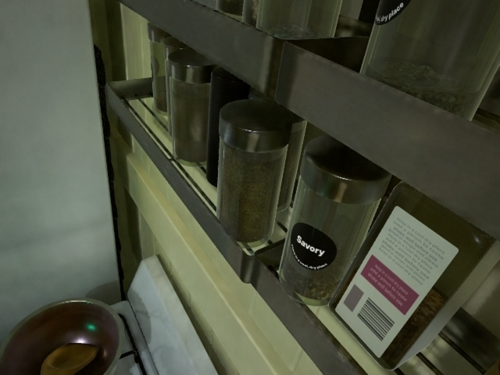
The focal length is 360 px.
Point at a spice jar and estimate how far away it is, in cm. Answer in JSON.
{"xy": [255, 176], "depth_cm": 21.0}
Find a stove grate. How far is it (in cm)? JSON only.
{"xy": [138, 358], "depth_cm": 65.7}
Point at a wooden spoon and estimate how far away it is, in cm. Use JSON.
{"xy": [78, 355], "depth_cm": 59.7}
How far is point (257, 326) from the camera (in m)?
0.432
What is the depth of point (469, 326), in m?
0.198
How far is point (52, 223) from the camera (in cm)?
62.9
